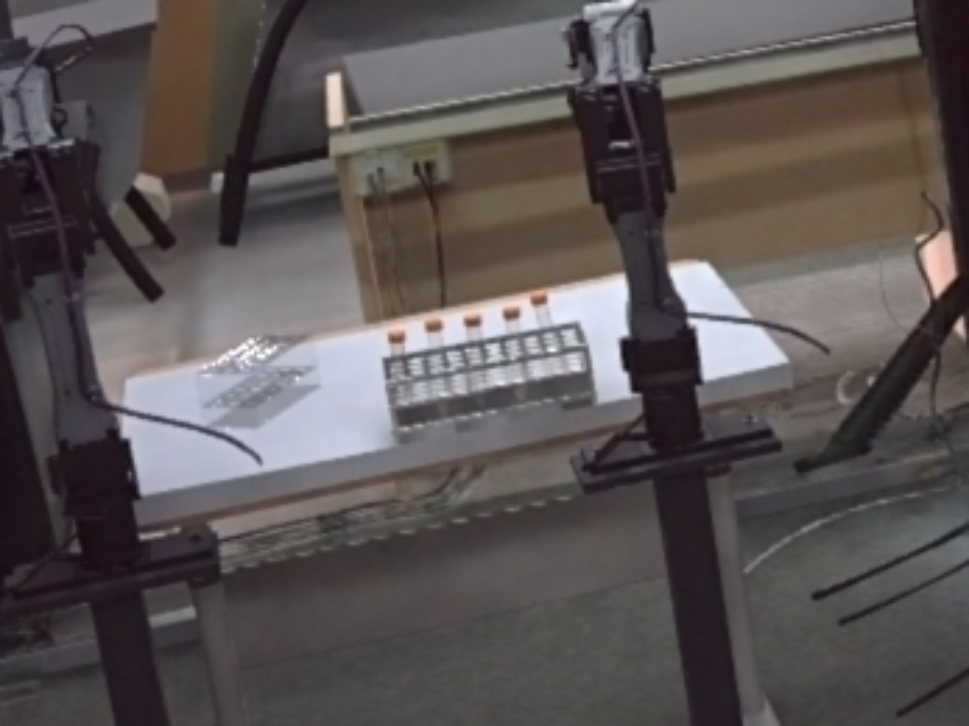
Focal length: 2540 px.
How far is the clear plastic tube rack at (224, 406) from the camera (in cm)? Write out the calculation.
True span ≈ 17.6 cm
Opposite edges: (201, 416), (315, 347)
Apparent span = sqrt((315 - 201)^2 + (416 - 347)^2) = 133 px
Depth = focal length * true span / apparent span = 2540 * 17.6 / 133 = 336.1 cm
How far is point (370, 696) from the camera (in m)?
3.937
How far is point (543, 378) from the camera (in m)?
3.030
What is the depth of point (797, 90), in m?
4.757
